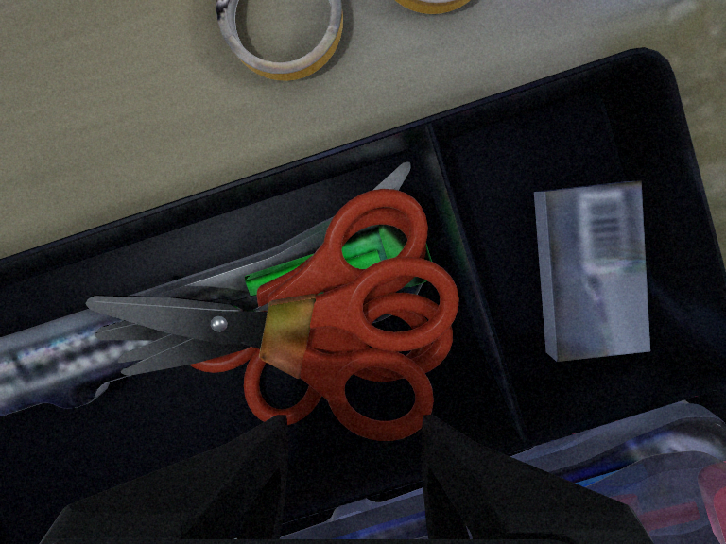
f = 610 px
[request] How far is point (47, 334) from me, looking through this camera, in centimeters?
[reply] 17.5 centimeters
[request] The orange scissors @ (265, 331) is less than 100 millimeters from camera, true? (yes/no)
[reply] no
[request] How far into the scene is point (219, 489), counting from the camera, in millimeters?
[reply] 93 millimeters
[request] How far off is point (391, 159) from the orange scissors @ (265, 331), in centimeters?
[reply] 6.7 centimeters
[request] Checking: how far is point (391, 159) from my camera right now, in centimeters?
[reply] 18.6 centimeters
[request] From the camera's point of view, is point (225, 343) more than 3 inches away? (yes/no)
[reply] yes
